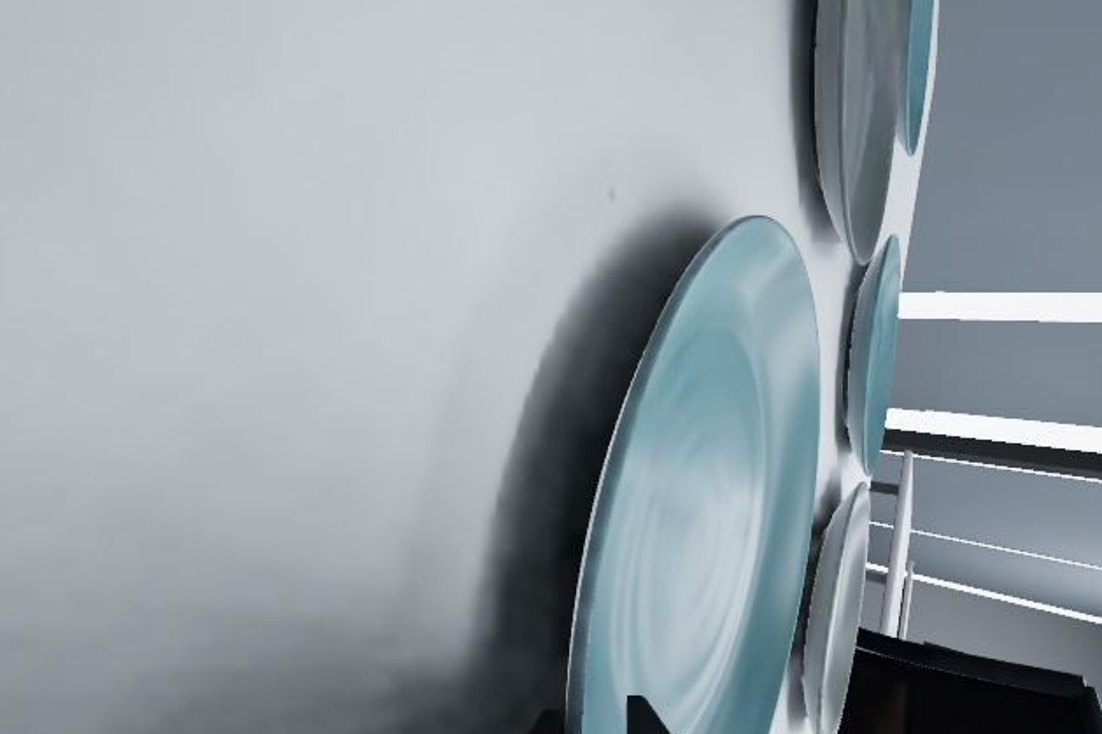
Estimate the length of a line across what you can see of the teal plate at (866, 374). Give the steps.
Physical size ≈ 14.9 cm
Opposite edges: (859, 463), (880, 249)
Size in pixels = √((880 - 859)² + (463 - 249)²) = 215 px
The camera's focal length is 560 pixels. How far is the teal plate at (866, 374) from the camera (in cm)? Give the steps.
Depth = focal length · physical size / size in pixels = 560 · 14.9 / 215 = 38.8 cm
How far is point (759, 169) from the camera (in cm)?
19.6
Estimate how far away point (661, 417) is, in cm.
13.3
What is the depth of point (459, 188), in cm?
8.2
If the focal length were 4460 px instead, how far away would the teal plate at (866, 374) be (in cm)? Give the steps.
Depth = focal length · physical size / size in pixels = 4460 · 14.9 / 215 = 309.1 cm
